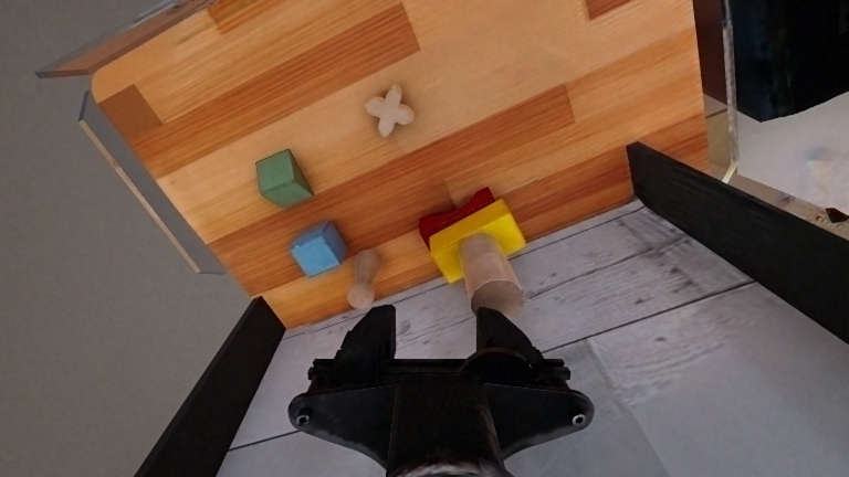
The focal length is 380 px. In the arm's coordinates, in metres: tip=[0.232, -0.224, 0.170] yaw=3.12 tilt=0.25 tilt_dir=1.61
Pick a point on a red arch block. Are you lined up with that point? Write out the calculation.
Red arch block: pixel (435, 225)
Where the gripper would land: (430, 255)
Gap right in the picture ≈ 0.004 m
Gap up in the picture ≈ 0.009 m
Picture right, in the arm's axes = (cos(yaw), sin(yaw)) = (cos(3.12), sin(3.12)) = (-1.000, 0.022)
Picture up, in the arm's axes = (-sin(yaw), cos(yaw)) = (-0.022, -1.000)
Move = gap right * picture right + gap up * picture up = 0.004 * (-1.000, 0.022) + 0.009 * (-0.022, -1.000) = (-0.004, -0.009) m
Goal = tip + move = (0.232, -0.224) + (-0.004, -0.009) = (0.228, -0.233) m
Length of the move = sqrt((-0.004)^2 + (-0.009)^2) = 0.010 m
Lined up (within 0.02 m)? 0.010 < 0.02, so yes
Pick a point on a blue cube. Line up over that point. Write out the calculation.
Blue cube: pixel (314, 260)
Where the gripper would land: (430, 255)
Gap right in the picture ≈ -0.089 m
Gap up in the picture ≈ -0.019 m
Picture right, in the arm's axes = (cos(yaw), sin(yaw)) = (cos(3.12), sin(3.12)) = (-1.000, 0.022)
Picture up, in the arm's axes = (-sin(yaw), cos(yaw)) = (-0.022, -1.000)
Move = gap right * picture right + gap up * picture up = -0.089 * (-1.000, 0.022) + (-0.019) * (-0.022, -1.000) = (0.089, 0.017) m
Goal = tip + move = (0.232, -0.224) + (0.089, 0.017) = (0.321, -0.207) m
Length of the move = sqrt(0.089^2 + 0.017^2) = 0.091 m
Lined up to begin with (within 0.02 m)? 0.091 >= 0.02, so no
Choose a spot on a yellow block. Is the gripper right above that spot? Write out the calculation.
Yellow block: pixel (448, 254)
Where the gripper would land: (430, 255)
Gap right in the picture ≈ 0.012 m
Gap up in the picture ≈ 0.000 m
Picture right, in the arm's axes = (cos(yaw), sin(yaw)) = (cos(3.12), sin(3.12)) = (-1.000, 0.022)
Picture up, in the arm's axes = (-sin(yaw), cos(yaw)) = (-0.022, -1.000)
Move = gap right * picture right + gap up * picture up = 0.012 * (-1.000, 0.022) + 0.000 * (-0.022, -1.000) = (-0.012, 0.000) m
Goal = tip + move = (0.232, -0.224) + (-0.012, 0.000) = (0.220, -0.224) m
Length of the move = sqrt((-0.012)^2 + 0.000^2) = 0.012 m
Lined up (within 0.02 m)? 0.012 < 0.02, so yes
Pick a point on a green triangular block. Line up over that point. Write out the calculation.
Green triangular block: pixel (289, 182)
Where the gripper would land: (430, 255)
Gap right in the picture ≈ -0.102 m
Gap up in the picture ≈ 0.040 m
Picture right, in the arm's axes = (cos(yaw), sin(yaw)) = (cos(3.12), sin(3.12)) = (-1.000, 0.022)
Picture up, in the arm's axes = (-sin(yaw), cos(yaw)) = (-0.022, -1.000)
Move = gap right * picture right + gap up * picture up = -0.102 * (-1.000, 0.022) + 0.040 * (-0.022, -1.000) = (0.101, -0.042) m
Goal = tip + move = (0.232, -0.224) + (0.101, -0.042) = (0.333, -0.266) m
Length of the move = sqrt(0.101^2 + (-0.042)^2) = 0.109 m
Lined up to begin with (within 0.02 m)? 0.109 >= 0.02, so no
